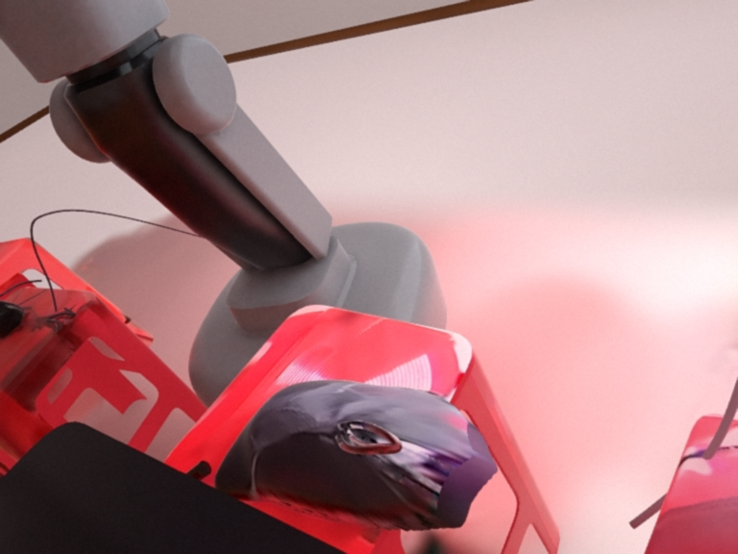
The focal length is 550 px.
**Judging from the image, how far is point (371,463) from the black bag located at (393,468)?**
2.1 cm

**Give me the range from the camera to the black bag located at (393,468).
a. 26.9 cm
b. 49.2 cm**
b. 49.2 cm

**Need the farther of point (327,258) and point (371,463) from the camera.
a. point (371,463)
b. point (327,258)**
b. point (327,258)

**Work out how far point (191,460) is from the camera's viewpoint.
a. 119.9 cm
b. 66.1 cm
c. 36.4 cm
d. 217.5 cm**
b. 66.1 cm

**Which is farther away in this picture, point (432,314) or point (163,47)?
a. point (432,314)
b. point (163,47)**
a. point (432,314)

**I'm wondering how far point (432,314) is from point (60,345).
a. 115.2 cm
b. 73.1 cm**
b. 73.1 cm

